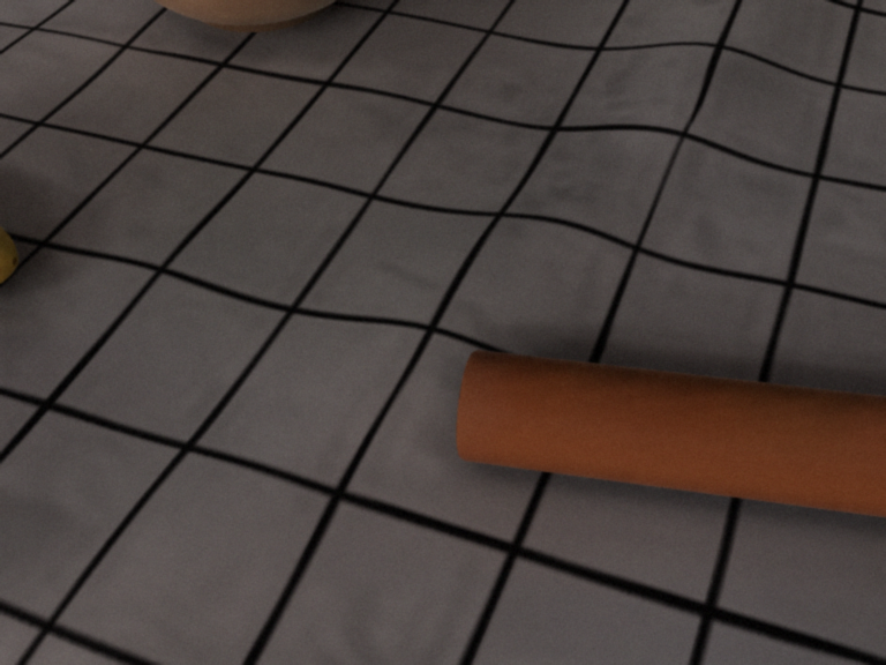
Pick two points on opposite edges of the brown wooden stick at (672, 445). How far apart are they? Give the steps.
True size ≈ 2.3 cm
Opposite edges: (668, 488), (681, 373)
Apparent size = √((681 − 668)² + (488 − 373)²) = 116 px
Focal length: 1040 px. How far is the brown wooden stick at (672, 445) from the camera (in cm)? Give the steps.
Distance = focal length × true size ÷ apparent size = 1040 × 2.3 ÷ 116 = 20.6 cm
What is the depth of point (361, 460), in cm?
22.2
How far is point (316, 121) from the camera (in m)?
0.318
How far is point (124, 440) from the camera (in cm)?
23.3
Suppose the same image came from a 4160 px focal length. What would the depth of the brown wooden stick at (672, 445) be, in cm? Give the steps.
Distance = focal length × true size ÷ apparent size = 4160 × 2.3 ÷ 116 = 82.5 cm
